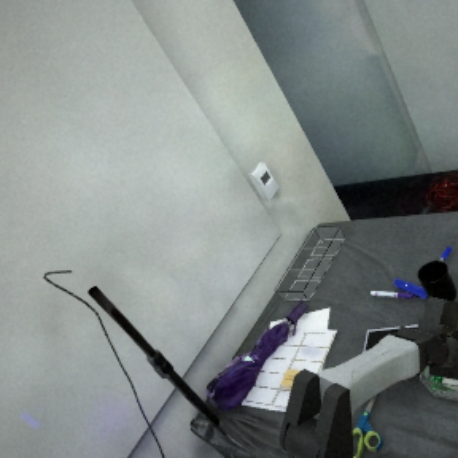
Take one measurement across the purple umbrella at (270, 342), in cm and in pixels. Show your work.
True size ≈ 42.0 cm
Endpoints: (213, 406), (305, 303)
Apparent size = sqrt((305 - 213)^2 + (406 - 303)^2) = 138 px
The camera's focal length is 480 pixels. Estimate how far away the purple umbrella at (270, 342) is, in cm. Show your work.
Distance from the camera = focal length * true size / apparent size = 480 * 42.0 / 138 = 146.1 cm
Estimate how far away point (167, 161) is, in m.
1.407
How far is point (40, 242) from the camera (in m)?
1.122
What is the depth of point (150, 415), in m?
1.318
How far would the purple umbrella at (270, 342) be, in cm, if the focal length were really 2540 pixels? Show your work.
Distance from the camera = focal length * true size / apparent size = 2540 * 42.0 / 138 = 773.0 cm
